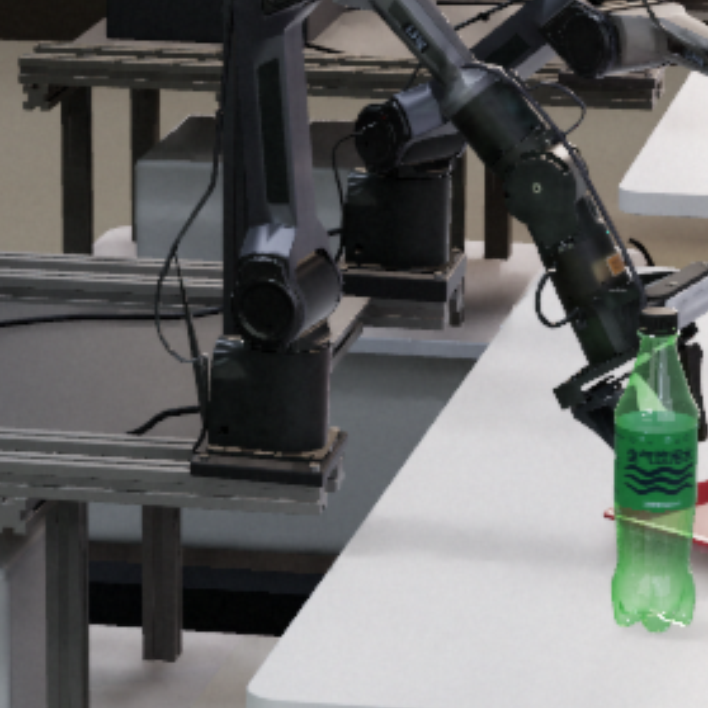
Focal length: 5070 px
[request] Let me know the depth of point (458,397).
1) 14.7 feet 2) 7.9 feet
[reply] 1) 14.7 feet
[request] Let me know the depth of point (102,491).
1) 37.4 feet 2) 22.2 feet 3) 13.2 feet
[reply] 3) 13.2 feet
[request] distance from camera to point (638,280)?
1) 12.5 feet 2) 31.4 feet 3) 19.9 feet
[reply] 1) 12.5 feet
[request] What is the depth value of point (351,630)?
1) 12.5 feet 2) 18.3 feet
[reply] 1) 12.5 feet
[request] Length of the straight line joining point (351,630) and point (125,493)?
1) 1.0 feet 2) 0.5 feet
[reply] 1) 1.0 feet
